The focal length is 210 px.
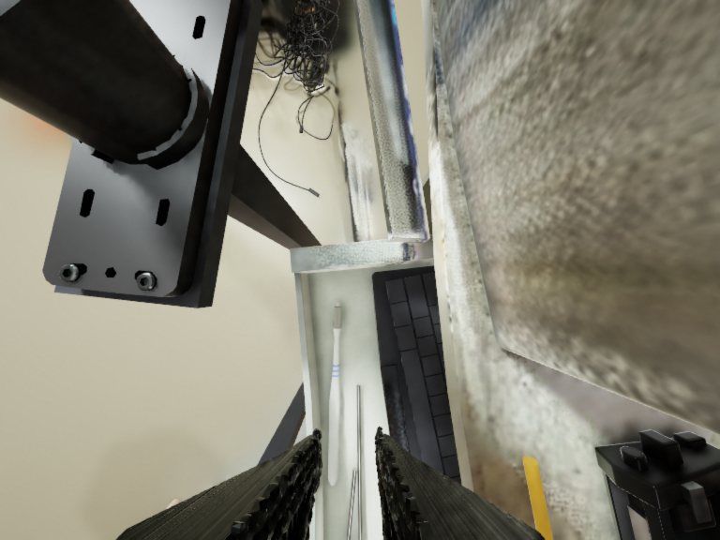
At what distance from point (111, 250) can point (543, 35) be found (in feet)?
0.677

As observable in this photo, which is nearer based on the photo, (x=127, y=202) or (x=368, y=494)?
(x=127, y=202)

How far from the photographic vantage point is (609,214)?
0.060 meters

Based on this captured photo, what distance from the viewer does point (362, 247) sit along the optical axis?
173 mm

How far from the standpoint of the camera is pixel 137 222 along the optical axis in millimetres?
111

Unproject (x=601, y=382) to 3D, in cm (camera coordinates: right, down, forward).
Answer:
(8.0, 3.7, 6.9)

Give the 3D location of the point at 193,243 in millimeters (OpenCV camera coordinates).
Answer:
(-92, -15, 116)

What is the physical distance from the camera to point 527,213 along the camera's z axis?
0.281 ft

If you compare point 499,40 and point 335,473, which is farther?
point 335,473

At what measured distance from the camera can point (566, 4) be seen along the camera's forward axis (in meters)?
0.062

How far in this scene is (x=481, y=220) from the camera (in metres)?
0.115

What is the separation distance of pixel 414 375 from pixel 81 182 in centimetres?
27.0

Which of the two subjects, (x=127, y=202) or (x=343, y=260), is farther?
(x=343, y=260)

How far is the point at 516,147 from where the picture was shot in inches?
3.39

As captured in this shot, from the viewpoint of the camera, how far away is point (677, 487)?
0.311 ft

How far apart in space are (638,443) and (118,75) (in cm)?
30.0

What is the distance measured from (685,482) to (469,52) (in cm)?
22.7
